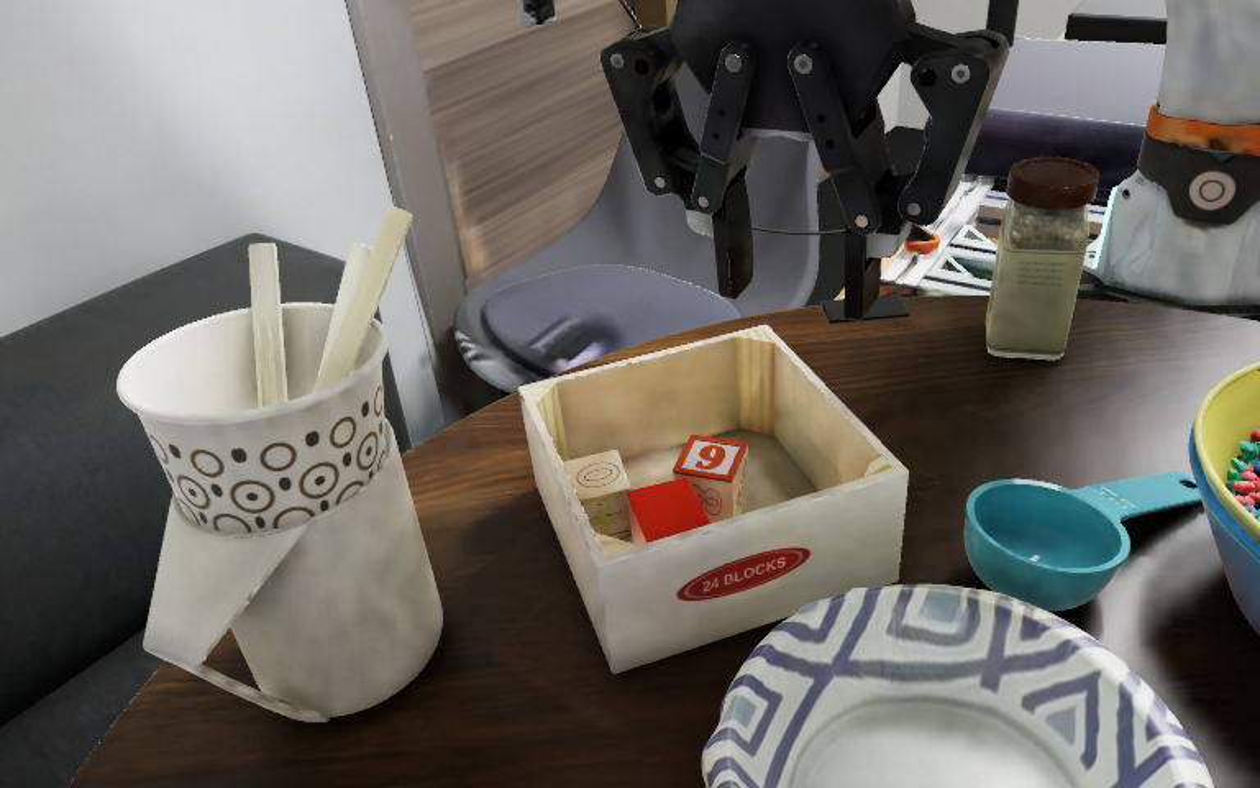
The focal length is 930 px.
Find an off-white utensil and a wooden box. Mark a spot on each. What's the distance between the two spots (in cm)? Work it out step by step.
Off-white utensil: pixel (268, 260), depth ≈ 35.3 cm
Wooden box: pixel (793, 513), depth ≈ 36.1 cm
Gap in the image plane ≈ 22.2 cm
Depth gap = 36.1 − 35.3 = 0.8 cm
Total distance = √(gap in the image plane² + depth gap²) = √(22.2² + 0.8²) = 22.2 cm
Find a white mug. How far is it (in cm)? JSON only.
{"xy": [335, 616], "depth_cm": 33.8}
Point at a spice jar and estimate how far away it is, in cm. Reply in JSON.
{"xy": [1039, 266], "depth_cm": 50.4}
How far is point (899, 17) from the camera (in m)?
0.29
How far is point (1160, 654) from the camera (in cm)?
36.3
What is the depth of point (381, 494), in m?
0.34
